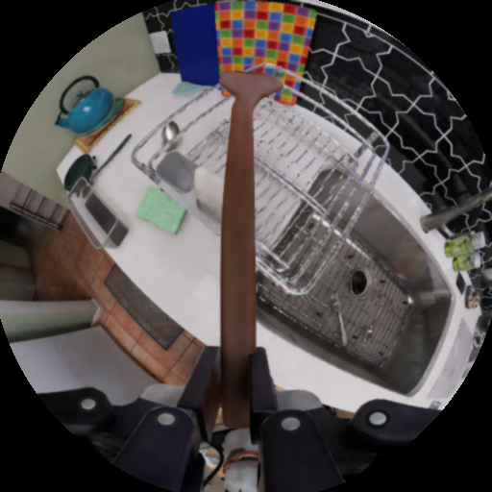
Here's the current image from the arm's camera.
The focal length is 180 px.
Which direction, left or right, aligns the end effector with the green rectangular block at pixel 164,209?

Left

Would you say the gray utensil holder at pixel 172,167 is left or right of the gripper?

Left

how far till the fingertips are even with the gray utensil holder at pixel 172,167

Approximately 15.6 centimetres

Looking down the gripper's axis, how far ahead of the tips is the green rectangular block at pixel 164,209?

Approximately 23.4 centimetres

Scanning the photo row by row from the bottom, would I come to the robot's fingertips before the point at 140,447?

No

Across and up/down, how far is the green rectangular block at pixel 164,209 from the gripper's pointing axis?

Left 15.3 centimetres / up 14.4 centimetres

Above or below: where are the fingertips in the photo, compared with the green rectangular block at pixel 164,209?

Below

